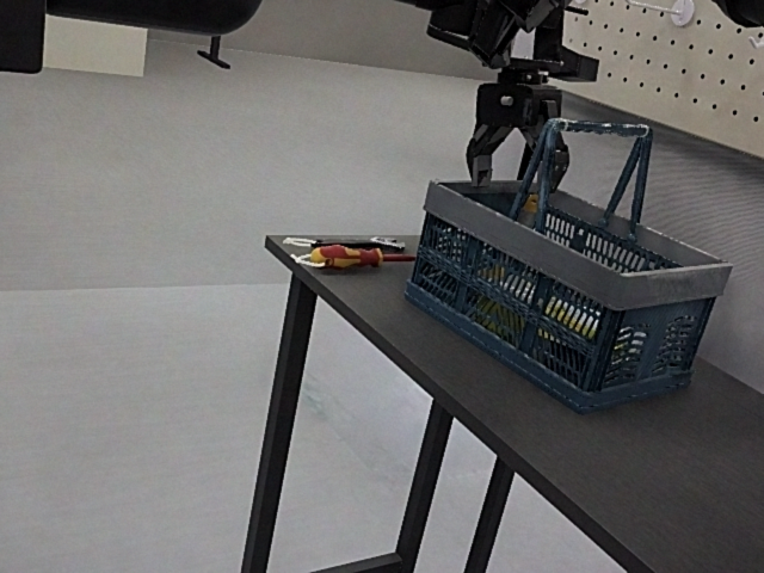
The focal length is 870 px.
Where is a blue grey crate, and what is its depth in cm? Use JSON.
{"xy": [646, 305], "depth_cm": 86.3}
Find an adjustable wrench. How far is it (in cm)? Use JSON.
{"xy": [380, 244], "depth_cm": 123.1}
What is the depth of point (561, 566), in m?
2.055
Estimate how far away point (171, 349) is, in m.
2.676
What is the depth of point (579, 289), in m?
0.864
